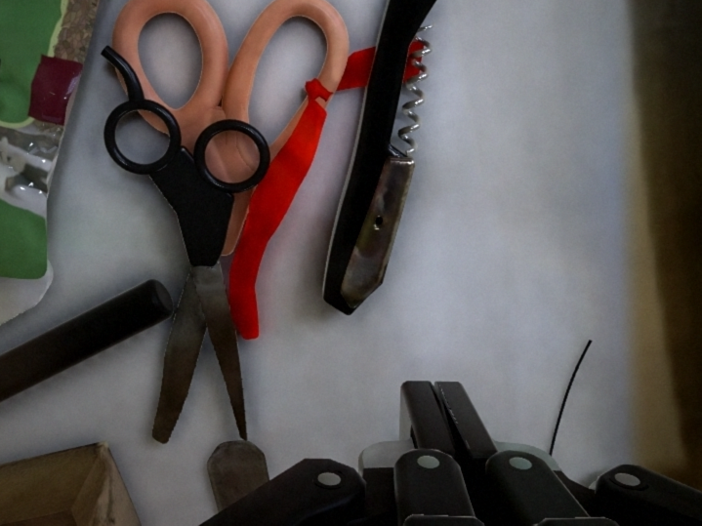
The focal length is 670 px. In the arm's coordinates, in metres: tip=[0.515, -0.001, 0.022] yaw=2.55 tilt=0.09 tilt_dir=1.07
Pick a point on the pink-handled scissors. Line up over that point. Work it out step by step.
Pink-handled scissors: pixel (339, 69)
Where the gripper would land: (383, 277)
Offset right in the image: about -0.021 m
Offset up in the image: about 0.079 m
Image right, in the arm's axes = (cos(yaw), sin(yaw)) = (cos(2.55), sin(2.55)) = (-0.830, 0.558)
Image up, in the arm's axes = (-sin(yaw), cos(yaw)) = (-0.558, -0.830)
Move = offset right * image right + offset up * image up = -0.021 * (-0.830, 0.558) + 0.079 * (-0.558, -0.830) = (-0.027, -0.077) m
Goal = tip + move = (0.515, -0.001) + (-0.027, -0.077) = (0.488, -0.078) m
Distance to move = sqrt((-0.027)^2 + (-0.077)^2) = 0.082 m
Already lined up (within 0.02 m)? 0.082 >= 0.02, so no
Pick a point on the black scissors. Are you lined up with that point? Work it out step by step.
Black scissors: pixel (177, 175)
Where the gripper would land: (383, 277)
Offset right in the image: about -0.080 m
Offset up in the image: about 0.039 m
Image right, in the arm's axes = (cos(yaw), sin(yaw)) = (cos(2.55), sin(2.55)) = (-0.830, 0.558)
Image up, in the arm's axes = (-sin(yaw), cos(yaw)) = (-0.558, -0.830)
Move = offset right * image right + offset up * image up = -0.080 * (-0.830, 0.558) + 0.039 * (-0.558, -0.830) = (0.045, -0.077) m
Goal = tip + move = (0.515, -0.001) + (0.045, -0.077) = (0.560, -0.078) m
Distance to move = sqrt(0.045^2 + (-0.077)^2) = 0.089 m
Lined up (within 0.02 m)? 0.089 >= 0.02, so no
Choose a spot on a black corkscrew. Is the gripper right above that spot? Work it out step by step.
Black corkscrew: pixel (392, 176)
Where the gripper would land: (383, 277)
Offset right in the image: about 0.001 m
Offset up in the image: about 0.042 m
Image right, in the arm's axes = (cos(yaw), sin(yaw)) = (cos(2.55), sin(2.55)) = (-0.830, 0.558)
Image up, in the arm's axes = (-sin(yaw), cos(yaw)) = (-0.558, -0.830)
Move = offset right * image right + offset up * image up = 0.001 * (-0.830, 0.558) + 0.042 * (-0.558, -0.830) = (-0.024, -0.034) m
Goal = tip + move = (0.515, -0.001) + (-0.024, -0.034) = (0.491, -0.035) m
Distance to move = sqrt((-0.024)^2 + (-0.034)^2) = 0.042 m
Lined up (within 0.02 m)? 0.042 >= 0.02, so no
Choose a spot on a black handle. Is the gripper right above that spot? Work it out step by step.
Black handle: pixel (14, 367)
Where the gripper would land: (383, 277)
Offset right in the image: about -0.148 m
Offset up in the image: about -0.042 m
Image right, in the arm's axes = (cos(yaw), sin(yaw)) = (cos(2.55), sin(2.55)) = (-0.830, 0.558)
Image up, in the arm's axes = (-sin(yaw), cos(yaw)) = (-0.558, -0.830)
Move = offset right * image right + offset up * image up = -0.148 * (-0.830, 0.558) + (-0.042) * (-0.558, -0.830) = (0.146, -0.048) m
Goal = tip + move = (0.515, -0.001) + (0.146, -0.048) = (0.661, -0.049) m
Distance to move = sqrt(0.146^2 + (-0.048)^2) = 0.154 m
Lined up (within 0.02 m)? 0.154 >= 0.02, so no
